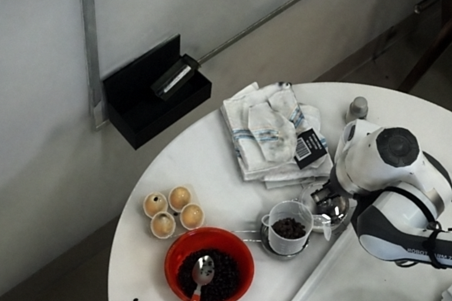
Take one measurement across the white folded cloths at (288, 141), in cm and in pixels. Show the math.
Real size ≈ 15.3 cm
Endpoints: (266, 102), (303, 168)
Size in the image = √((303 − 266)² + (168 − 102)²) = 76 px
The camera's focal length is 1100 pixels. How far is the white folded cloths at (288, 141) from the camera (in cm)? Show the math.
Distance = focal length × real size / size in the image = 1100 × 15.3 / 76 = 221.4 cm
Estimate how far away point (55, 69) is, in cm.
214.1
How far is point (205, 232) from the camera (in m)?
2.04
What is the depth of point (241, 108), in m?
2.19
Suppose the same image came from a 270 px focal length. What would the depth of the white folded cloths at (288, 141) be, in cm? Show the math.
Distance = focal length × real size / size in the image = 270 × 15.3 / 76 = 54.4 cm
